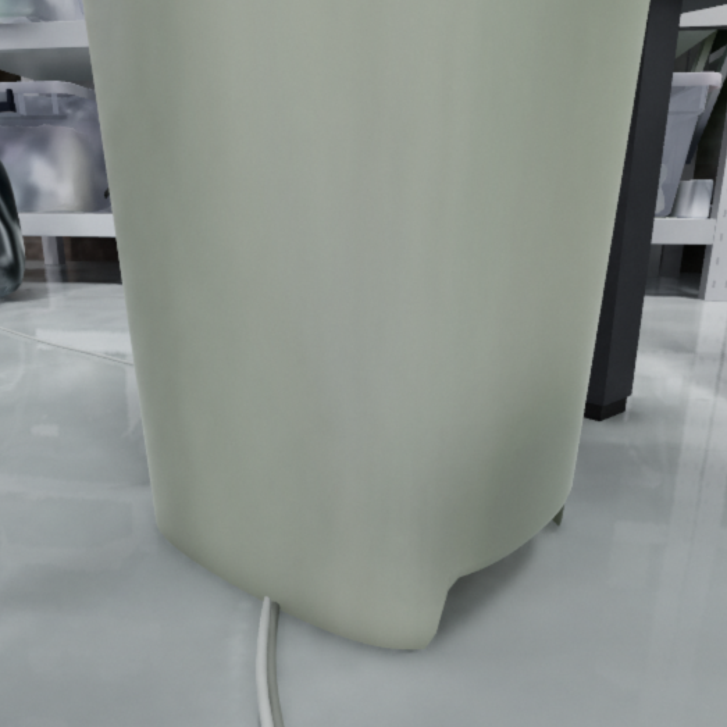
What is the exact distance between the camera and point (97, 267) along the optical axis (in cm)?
215.4

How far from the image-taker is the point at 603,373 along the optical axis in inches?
23.71

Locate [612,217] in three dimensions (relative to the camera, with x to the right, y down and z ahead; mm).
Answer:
(123, -72, 323)

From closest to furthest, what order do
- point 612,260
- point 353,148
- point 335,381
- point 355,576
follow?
point 353,148
point 335,381
point 355,576
point 612,260

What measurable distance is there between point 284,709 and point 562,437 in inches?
7.14

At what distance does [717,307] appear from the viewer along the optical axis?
134.9 centimetres

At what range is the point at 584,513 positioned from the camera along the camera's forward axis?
42.5 cm

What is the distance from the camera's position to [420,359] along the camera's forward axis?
0.822 ft

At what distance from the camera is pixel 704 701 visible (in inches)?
10.23

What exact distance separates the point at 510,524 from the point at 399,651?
7.7 centimetres

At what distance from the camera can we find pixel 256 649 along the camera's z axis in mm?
288

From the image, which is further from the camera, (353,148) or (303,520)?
(303,520)

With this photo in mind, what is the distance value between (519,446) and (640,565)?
14.0 centimetres

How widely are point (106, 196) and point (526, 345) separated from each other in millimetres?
1758

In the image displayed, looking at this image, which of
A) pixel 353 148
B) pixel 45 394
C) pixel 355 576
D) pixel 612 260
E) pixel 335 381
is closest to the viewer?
pixel 353 148

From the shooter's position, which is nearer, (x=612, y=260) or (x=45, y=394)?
(x=612, y=260)

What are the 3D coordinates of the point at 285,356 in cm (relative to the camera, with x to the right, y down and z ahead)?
(-3.3, -0.3, 27.5)

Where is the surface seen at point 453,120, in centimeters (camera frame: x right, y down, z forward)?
(3.1, -8.4, 22.7)

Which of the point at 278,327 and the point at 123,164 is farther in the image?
the point at 123,164

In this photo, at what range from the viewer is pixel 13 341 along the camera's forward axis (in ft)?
3.16

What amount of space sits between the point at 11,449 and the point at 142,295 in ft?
0.92

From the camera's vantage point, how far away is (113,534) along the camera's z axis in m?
0.39

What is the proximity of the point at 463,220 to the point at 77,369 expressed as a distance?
0.69 m
